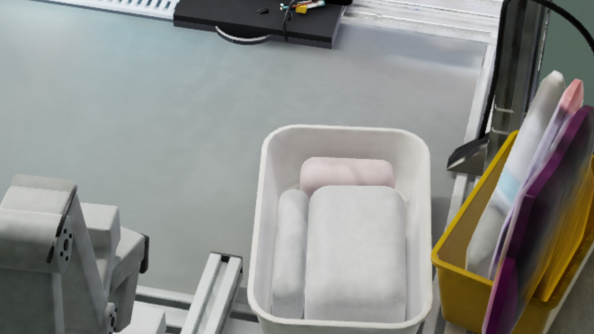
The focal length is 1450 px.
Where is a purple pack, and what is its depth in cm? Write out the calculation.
Position in the image: (533, 259)
Edges: (520, 317), (583, 106)
Size in pixels = sqrt((583 - 520)^2 + (317 - 106)^2) = 220 px
Real size ≈ 18.3 cm
Depth = focal length * real size / size in pixels = 1450 * 18.3 / 220 = 120.6 cm
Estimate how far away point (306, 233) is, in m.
1.319
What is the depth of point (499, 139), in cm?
143.0
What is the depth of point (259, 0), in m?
1.628
